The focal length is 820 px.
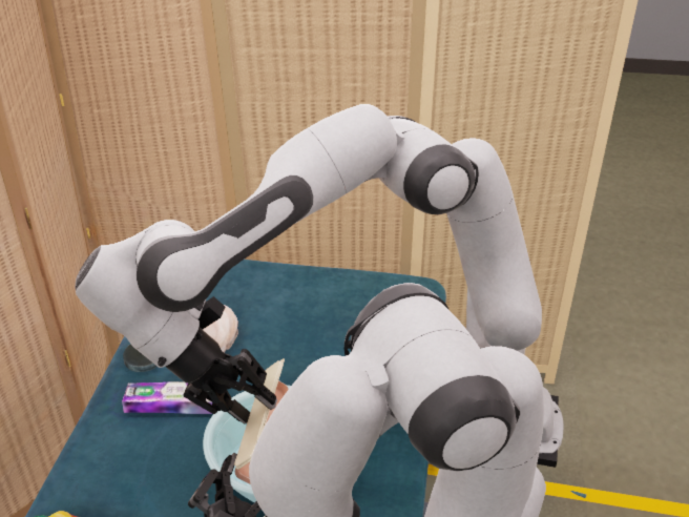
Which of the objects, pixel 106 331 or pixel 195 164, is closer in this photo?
pixel 195 164

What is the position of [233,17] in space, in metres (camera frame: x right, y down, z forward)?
(-0.276, -0.601, 2.031)

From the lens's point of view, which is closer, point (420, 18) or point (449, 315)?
point (449, 315)

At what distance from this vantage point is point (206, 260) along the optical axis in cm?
104.4

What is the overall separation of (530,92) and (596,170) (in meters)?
0.302

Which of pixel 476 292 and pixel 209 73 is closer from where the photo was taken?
pixel 476 292

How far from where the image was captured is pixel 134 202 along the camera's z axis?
241.7 cm

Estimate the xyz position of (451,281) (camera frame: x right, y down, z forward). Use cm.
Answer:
(33.0, 7.0, 253.6)

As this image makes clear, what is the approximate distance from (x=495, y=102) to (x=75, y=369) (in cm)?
135.3

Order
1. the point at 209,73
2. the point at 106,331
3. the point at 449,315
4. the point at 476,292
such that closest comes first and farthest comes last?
the point at 449,315
the point at 476,292
the point at 209,73
the point at 106,331

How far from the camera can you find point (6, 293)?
6.348 feet

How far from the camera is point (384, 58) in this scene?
2104mm

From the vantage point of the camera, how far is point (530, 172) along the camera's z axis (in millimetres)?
2275

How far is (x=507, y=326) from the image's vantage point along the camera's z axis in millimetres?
1327

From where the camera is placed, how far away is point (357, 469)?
2.666 feet

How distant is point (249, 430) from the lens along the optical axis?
121.9 cm

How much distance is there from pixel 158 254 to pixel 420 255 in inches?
60.32

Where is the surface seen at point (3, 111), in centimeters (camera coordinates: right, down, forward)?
(-74.0, -31.8, 175.8)

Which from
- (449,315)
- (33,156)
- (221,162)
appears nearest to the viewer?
(449,315)

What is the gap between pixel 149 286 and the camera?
1.033 meters

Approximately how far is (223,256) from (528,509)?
507mm

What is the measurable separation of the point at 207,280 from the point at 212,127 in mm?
1251

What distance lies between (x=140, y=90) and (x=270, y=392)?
4.084 ft
